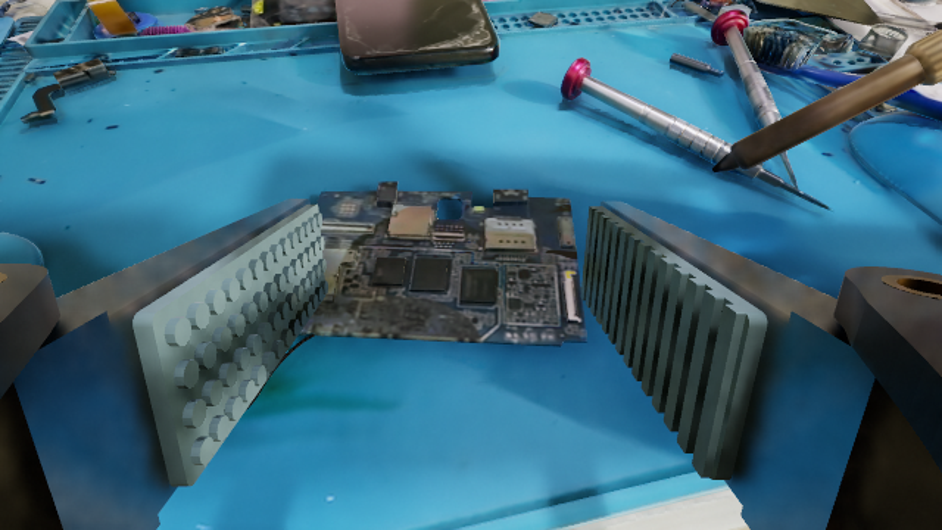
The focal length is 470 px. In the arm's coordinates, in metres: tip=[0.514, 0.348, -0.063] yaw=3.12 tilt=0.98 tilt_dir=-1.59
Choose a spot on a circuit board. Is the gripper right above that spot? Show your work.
Circuit board: at (498, 274)
Where the gripper would land: (456, 327)
Offset right in the picture ≈ 0.014 m
Offset up in the picture ≈ 0.019 m
Picture right, in the arm's axes = (cos(yaw), sin(yaw)) = (cos(3.12), sin(3.12)) = (-1.000, 0.022)
Picture up, in the arm's axes = (-sin(yaw), cos(yaw)) = (-0.022, -1.000)
Move = offset right × picture right + offset up × picture up = 0.014 × (-1.000, 0.022) + 0.019 × (-0.022, -1.000) = (-0.014, -0.019) m
Target = tip + move = (0.514, 0.348) + (-0.014, -0.019) = (0.500, 0.329) m
Distance to move = √((-0.014)² + (-0.019)²) = 0.024 m
Lined up (within 0.02 m)? 0.024 ≥ 0.02, so no
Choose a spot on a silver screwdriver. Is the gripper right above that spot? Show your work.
Silver screwdriver: at (643, 114)
Where the gripper would land: (456, 327)
Offset right in the picture ≈ 0.079 m
Offset up in the picture ≈ 0.098 m
Picture right, in the arm's axes = (cos(yaw), sin(yaw)) = (cos(3.12), sin(3.12)) = (-1.000, 0.022)
Picture up, in the arm's axes = (-sin(yaw), cos(yaw)) = (-0.022, -1.000)
Move = offset right × picture right + offset up × picture up = 0.079 × (-1.000, 0.022) + 0.098 × (-0.022, -1.000) = (-0.081, -0.096) m
Target = tip + move = (0.514, 0.348) + (-0.081, -0.096) = (0.433, 0.252) m
Distance to move = √((-0.081)² + (-0.096)²) = 0.126 m
Lined up (within 0.02 m)? 0.126 ≥ 0.02, so no
